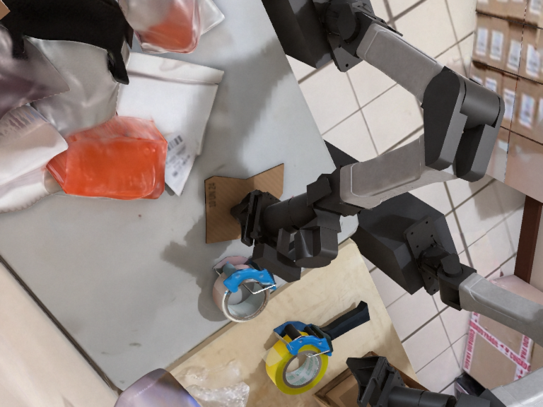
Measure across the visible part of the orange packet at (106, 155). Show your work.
Real span: about 12.2 cm
Edge pixels: (103, 197), (110, 120)
Span in the image = sqrt((110 - 103)^2 + (197 - 120)^2) = 77 px
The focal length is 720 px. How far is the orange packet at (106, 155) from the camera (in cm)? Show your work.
Distance = focal length * real span / span in the image = 720 * 12.2 / 77 = 114.1 cm
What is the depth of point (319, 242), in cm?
110.8
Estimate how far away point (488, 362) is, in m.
2.793
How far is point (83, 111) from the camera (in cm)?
106.6
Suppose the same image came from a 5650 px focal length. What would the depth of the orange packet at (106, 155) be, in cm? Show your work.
Distance = focal length * real span / span in the image = 5650 * 12.2 / 77 = 895.2 cm
